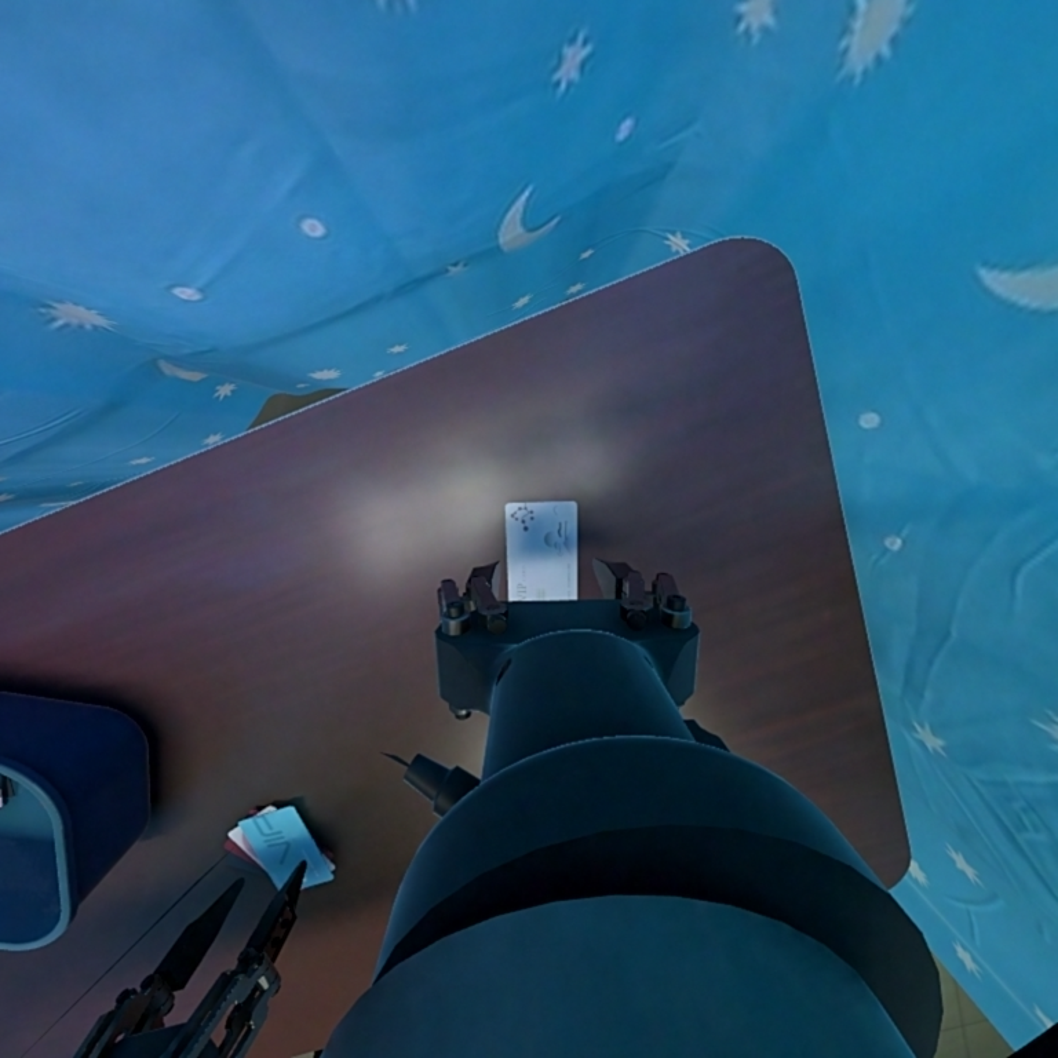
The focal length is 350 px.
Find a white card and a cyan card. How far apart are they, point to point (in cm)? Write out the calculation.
White card: at (531, 550), depth ≈ 26.9 cm
Cyan card: at (287, 831), depth ≈ 30.9 cm
Gap in the image plane ≈ 33.2 cm
Depth gap = 30.9 - 26.9 = 4.0 cm
Total distance = √(gap in the image plane² + depth gap²) = √(33.2² + 4.0²) = 33.4 cm
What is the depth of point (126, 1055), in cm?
20.1
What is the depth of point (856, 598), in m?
0.280
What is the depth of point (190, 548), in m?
0.270
